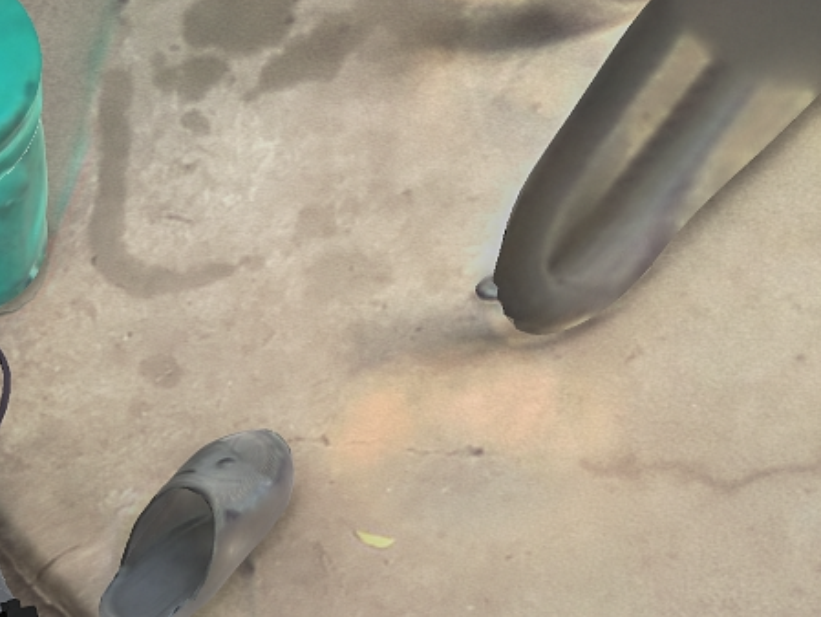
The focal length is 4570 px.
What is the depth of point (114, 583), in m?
4.375
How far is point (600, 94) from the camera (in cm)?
474.1
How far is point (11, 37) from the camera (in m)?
4.512
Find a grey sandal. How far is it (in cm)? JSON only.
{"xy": [172, 579], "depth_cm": 439.8}
